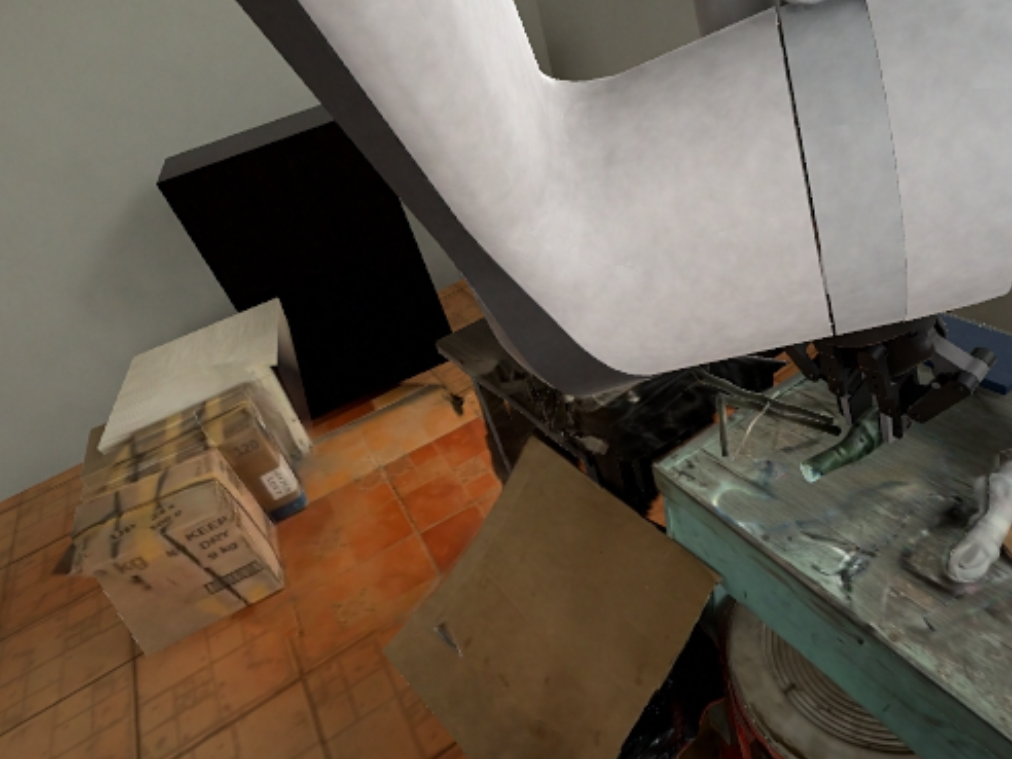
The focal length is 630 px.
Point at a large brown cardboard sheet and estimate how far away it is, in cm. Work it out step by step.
Position in the image: (544, 731)
Edges: (468, 756), (625, 502)
Size in pixels = √((625 − 468)² + (756 − 502)²) = 299 px
True size ≈ 42.7 cm
Distance from the camera = focal length × true size / size in pixels = 630 × 42.7 / 299 = 90.0 cm
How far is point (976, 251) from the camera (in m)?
0.154
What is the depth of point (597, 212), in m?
0.173
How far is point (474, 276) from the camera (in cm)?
18.0
